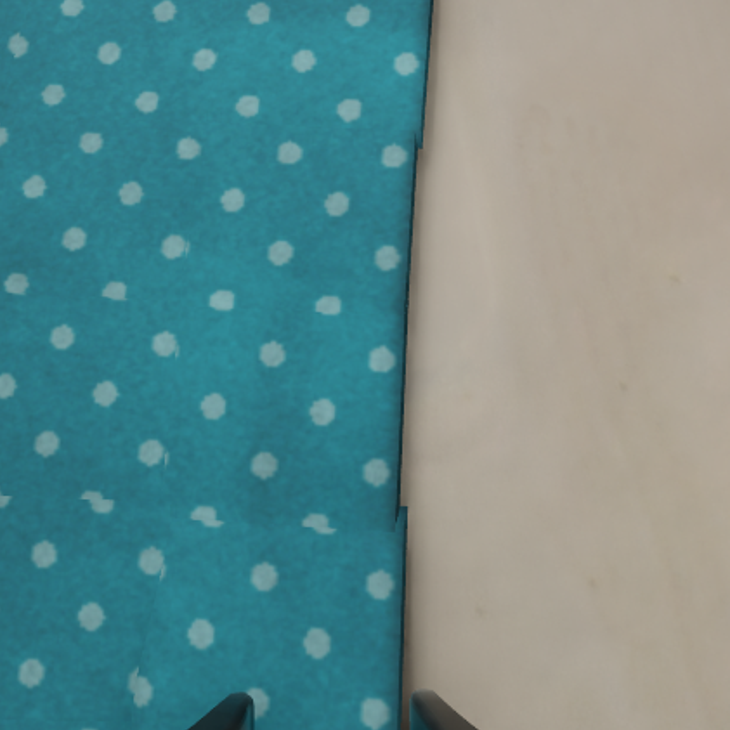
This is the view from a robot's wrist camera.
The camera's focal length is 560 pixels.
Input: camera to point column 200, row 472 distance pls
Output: 17.8 cm.
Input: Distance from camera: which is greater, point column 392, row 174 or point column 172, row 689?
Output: Point column 392, row 174.
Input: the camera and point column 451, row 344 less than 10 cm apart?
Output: No.
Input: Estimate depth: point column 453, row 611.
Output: 17.4 cm.
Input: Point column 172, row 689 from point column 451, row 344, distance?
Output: 13.8 cm.
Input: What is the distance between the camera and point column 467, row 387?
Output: 18.4 cm.
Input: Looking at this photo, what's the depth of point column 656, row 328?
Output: 18.5 cm.
